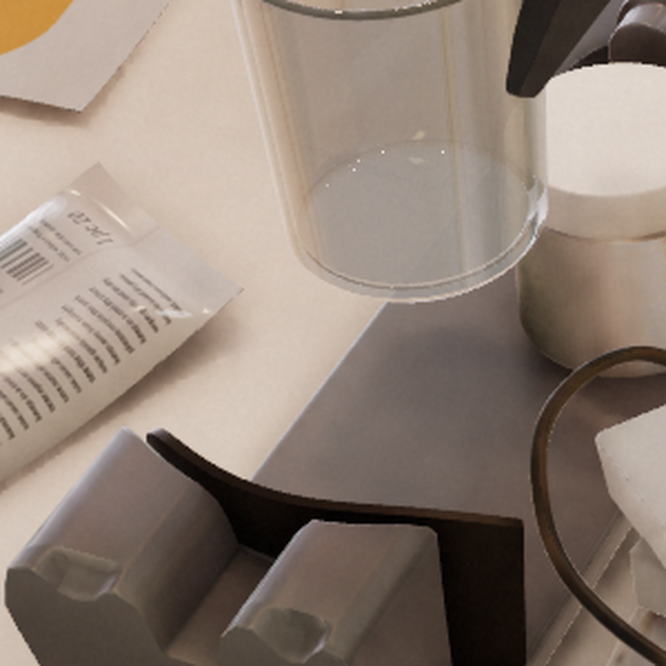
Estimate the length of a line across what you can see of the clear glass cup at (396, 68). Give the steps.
True size: about 6.3 cm
Endpoints: (248, 71), (507, 66)
Size in the image = sqrt((507 - 248)^2 + (71 - 66)^2) = 259 px
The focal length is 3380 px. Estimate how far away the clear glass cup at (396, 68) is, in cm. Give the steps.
Distance = focal length * true size / size in the image = 3380 * 6.3 / 259 = 82.2 cm
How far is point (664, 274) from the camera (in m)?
0.902
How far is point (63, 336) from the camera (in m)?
0.938
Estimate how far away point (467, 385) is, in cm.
92.1
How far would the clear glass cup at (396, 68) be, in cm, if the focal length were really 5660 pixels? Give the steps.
Distance = focal length * true size / size in the image = 5660 * 6.3 / 259 = 137.7 cm
